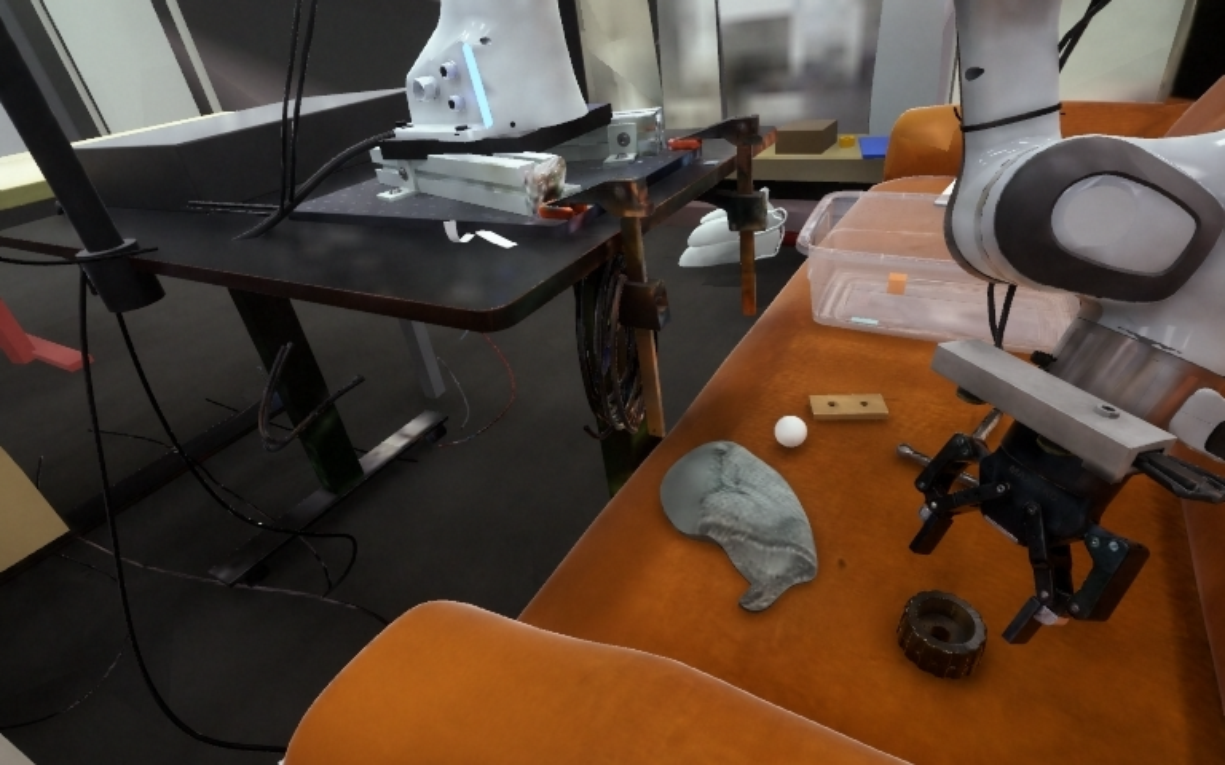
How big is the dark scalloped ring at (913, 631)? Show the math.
Actual size ≈ 6.4 cm
Opposite edges: (926, 672), (958, 597)
Apparent size = √((958 - 926)² + (672 - 597)²) = 82 px
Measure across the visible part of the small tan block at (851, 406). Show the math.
Actual size ≈ 8.8 cm
Opposite edges: (810, 407), (884, 406)
Apparent size = √((884 - 810)² + (407 - 406)²) = 74 px
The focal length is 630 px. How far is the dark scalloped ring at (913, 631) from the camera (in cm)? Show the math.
Distance from the camera = focal length × actual size / apparent size = 630 × 6.4 / 82 = 49.2 cm
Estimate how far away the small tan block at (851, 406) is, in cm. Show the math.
Distance from the camera = focal length × actual size / apparent size = 630 × 8.8 / 74 = 74.9 cm
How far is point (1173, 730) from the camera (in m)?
0.44
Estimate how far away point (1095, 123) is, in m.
1.36
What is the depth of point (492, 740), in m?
0.33
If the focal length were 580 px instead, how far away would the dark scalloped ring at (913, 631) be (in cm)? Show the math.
Distance from the camera = focal length × actual size / apparent size = 580 × 6.4 / 82 = 45.3 cm
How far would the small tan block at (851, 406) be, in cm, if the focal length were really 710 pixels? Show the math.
Distance from the camera = focal length × actual size / apparent size = 710 × 8.8 / 74 = 84.4 cm
